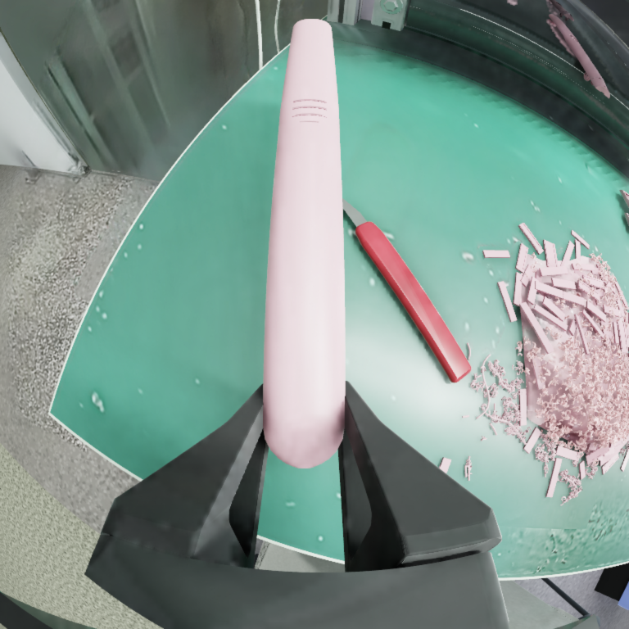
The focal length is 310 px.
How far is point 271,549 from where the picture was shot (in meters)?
0.592

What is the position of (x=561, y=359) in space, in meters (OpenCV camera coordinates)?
(0.167, 0.031, 0.161)

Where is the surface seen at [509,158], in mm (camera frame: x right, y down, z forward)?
(200, -159, 243)

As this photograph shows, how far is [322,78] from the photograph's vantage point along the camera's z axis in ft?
0.415

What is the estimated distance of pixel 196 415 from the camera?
166 millimetres

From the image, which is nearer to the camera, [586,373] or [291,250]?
[291,250]

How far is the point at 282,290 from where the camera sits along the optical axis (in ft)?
0.320

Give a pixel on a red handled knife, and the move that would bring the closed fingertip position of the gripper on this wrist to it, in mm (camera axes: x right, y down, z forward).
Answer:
[371,235], offset (41, -83, 80)

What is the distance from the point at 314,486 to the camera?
15.7 cm

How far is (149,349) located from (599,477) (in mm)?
362

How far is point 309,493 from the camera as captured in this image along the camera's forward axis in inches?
6.11

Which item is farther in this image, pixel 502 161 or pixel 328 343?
pixel 502 161

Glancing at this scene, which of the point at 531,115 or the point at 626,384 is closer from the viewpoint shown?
the point at 626,384

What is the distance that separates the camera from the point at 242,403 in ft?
0.557

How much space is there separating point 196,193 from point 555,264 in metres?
0.301

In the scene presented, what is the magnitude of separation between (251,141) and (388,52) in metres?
0.264

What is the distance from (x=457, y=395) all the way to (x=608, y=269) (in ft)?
0.742

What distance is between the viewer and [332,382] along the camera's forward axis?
0.091 metres
